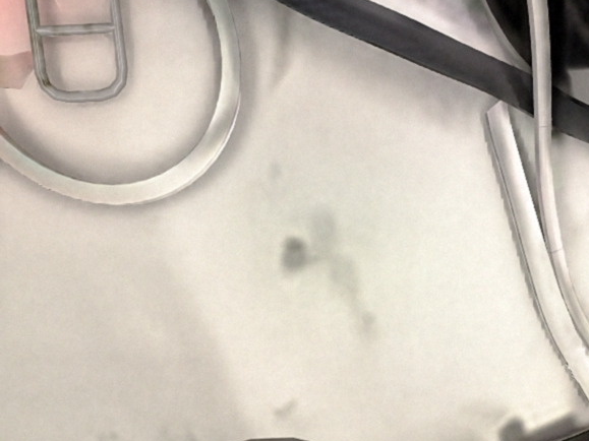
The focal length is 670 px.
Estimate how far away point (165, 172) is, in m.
0.180
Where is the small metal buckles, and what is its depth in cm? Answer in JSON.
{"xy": [115, 24], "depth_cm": 18.1}
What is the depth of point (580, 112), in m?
0.182
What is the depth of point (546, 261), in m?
0.188
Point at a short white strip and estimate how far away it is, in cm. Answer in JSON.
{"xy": [514, 171], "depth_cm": 18.6}
